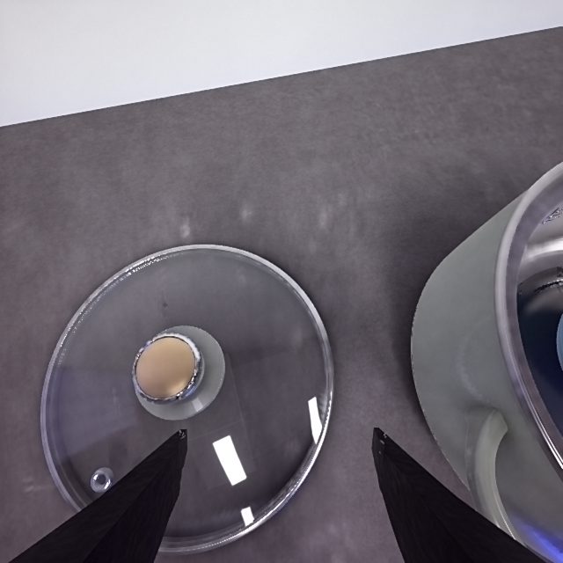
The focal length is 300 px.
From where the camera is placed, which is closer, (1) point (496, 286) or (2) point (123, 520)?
(2) point (123, 520)

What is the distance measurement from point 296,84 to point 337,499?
0.438 m

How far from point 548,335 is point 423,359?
0.296 feet

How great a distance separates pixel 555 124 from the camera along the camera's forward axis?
1.138 feet

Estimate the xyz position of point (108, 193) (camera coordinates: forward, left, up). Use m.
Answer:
(0.328, 0.186, 0.094)

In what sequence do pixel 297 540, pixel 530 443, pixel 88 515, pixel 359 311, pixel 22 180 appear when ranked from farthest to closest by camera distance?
pixel 22 180 > pixel 359 311 > pixel 297 540 > pixel 530 443 > pixel 88 515

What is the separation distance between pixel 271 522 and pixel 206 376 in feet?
0.375

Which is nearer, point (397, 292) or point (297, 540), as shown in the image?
point (297, 540)

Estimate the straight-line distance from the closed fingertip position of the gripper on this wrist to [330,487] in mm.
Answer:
140

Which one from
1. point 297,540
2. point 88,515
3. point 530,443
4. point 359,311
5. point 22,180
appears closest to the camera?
point 88,515

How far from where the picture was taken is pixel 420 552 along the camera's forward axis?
8.6cm

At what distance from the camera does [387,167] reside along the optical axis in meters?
0.331

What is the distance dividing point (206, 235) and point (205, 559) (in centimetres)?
25.8

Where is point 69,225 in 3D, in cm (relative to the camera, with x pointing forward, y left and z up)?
(31.5, 21.9, 5.8)

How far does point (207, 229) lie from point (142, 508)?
253mm

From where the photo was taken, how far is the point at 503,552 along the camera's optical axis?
0.069 meters

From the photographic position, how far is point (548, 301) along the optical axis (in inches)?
8.65

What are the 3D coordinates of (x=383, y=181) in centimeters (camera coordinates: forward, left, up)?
(32.4, -10.9, 10.6)

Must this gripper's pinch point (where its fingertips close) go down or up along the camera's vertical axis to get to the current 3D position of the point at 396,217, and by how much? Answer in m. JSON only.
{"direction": "up", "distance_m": 0.129}

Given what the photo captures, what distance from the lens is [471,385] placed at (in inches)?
6.07

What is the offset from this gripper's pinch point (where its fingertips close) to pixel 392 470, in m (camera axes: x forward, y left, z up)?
(-0.022, -0.038, 0.003)

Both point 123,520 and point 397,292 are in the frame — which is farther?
point 397,292

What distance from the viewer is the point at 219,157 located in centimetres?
34.2

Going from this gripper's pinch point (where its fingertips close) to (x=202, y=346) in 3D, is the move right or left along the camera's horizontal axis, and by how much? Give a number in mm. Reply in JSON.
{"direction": "left", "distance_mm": 58}

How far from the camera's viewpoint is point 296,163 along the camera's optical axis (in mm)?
336

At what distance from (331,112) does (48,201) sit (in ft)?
1.090

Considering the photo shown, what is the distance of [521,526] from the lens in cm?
16.0
